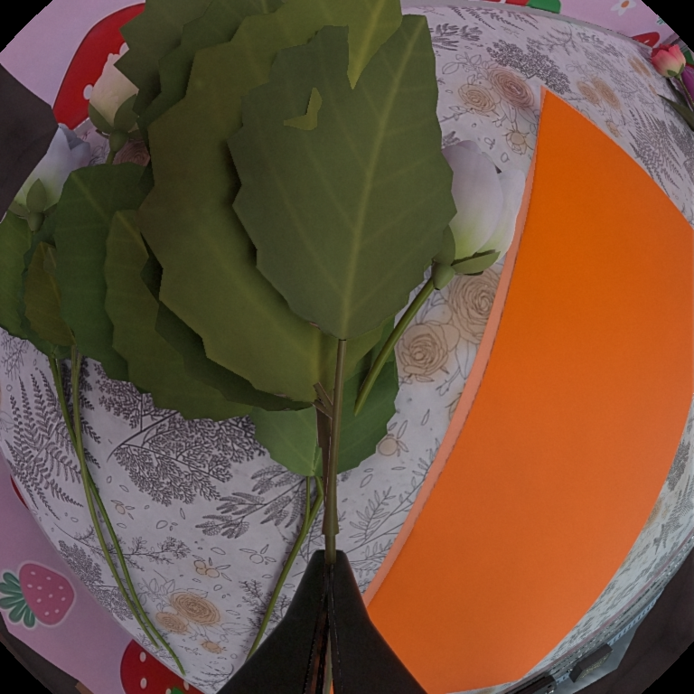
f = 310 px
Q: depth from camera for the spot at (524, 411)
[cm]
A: 15.7 centimeters.
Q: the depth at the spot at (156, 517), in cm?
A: 14.7 centimeters.
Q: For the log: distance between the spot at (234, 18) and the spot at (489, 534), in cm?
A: 25.1 centimeters.
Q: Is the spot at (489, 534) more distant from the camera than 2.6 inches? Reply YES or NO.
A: YES.
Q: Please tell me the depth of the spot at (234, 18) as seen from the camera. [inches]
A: 1.4 inches.
